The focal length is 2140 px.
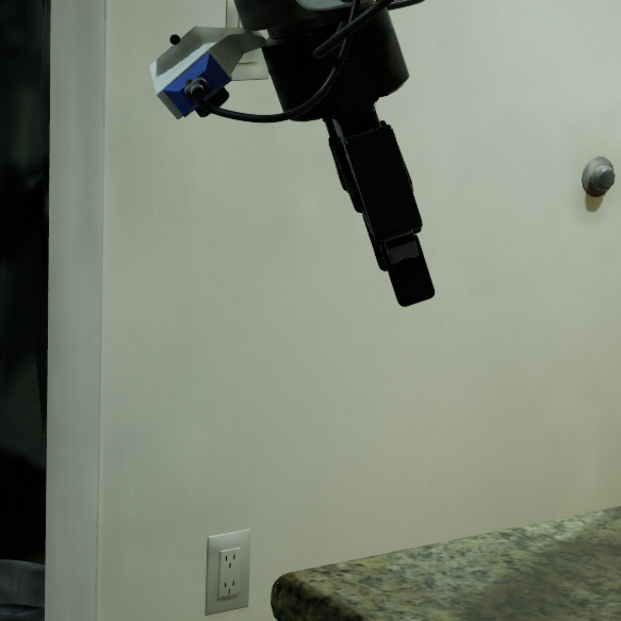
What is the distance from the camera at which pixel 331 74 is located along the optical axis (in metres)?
1.107

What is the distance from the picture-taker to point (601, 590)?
1449 millimetres

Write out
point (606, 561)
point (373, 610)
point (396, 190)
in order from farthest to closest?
point (606, 561) > point (373, 610) > point (396, 190)

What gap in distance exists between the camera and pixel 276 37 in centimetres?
119.5

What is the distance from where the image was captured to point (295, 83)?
1.190 m

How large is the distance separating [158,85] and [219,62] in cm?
4.1

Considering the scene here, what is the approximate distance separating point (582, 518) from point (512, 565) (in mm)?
121

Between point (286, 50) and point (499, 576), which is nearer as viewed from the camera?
point (286, 50)

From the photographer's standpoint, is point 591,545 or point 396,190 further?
point 591,545

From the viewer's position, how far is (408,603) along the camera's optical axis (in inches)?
55.65

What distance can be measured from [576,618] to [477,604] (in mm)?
66

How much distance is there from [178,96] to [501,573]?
19.52 inches

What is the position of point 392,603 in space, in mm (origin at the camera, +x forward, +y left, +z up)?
(1413, -54, -193)

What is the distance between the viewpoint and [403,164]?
3.802ft

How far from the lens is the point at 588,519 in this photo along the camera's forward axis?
1591 mm

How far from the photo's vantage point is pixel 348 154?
3.796 ft

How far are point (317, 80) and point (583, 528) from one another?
1.707 feet

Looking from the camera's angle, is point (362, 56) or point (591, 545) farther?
point (591, 545)

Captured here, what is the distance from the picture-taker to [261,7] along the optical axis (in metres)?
1.174

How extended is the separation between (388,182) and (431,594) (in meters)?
0.377

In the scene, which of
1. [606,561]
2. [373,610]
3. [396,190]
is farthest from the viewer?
[606,561]

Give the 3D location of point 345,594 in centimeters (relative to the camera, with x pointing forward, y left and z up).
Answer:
(142.5, -2.3, -18.9)

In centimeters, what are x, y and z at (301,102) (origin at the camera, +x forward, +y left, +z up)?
(119.3, 0.5, 11.6)
